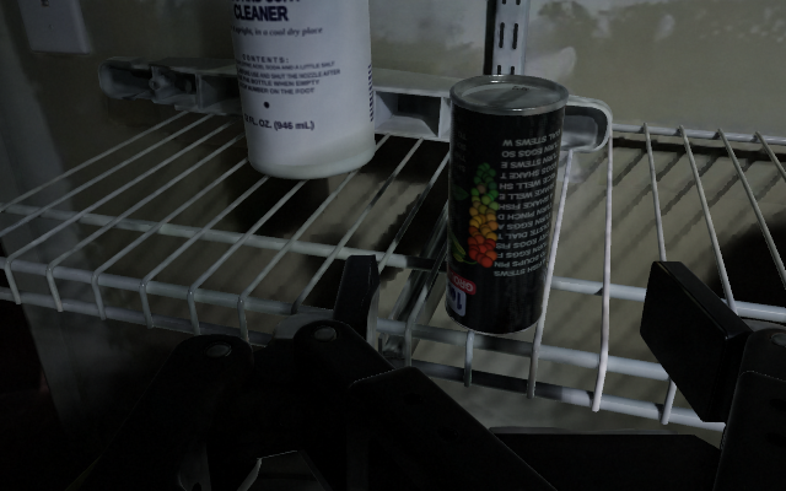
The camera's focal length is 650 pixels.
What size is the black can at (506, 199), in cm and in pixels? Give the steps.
Physical size ≈ 9.8 cm
Endpoints: (503, 336), (509, 75)
Apparent size = √((509 - 503)² + (336 - 75)²) = 261 px
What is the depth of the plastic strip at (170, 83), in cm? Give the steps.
Physical size ≈ 3.9 cm
Endpoints: (169, 105), (172, 57)
Apparent size = √((172 - 169)² + (105 - 57)²) = 48 px
Depth = focal length × physical size / apparent size = 650 × 3.9 / 48 = 52.8 cm
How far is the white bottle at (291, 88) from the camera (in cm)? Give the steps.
Physical size ≈ 7.7 cm
Endpoints: (239, 91), (371, 84)
Apparent size = √((371 - 239)² + (91 - 84)²) = 132 px
Depth = focal length × physical size / apparent size = 650 × 7.7 / 132 = 37.9 cm
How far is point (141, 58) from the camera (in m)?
0.555
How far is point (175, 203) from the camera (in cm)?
68.7
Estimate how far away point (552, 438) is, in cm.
9.6
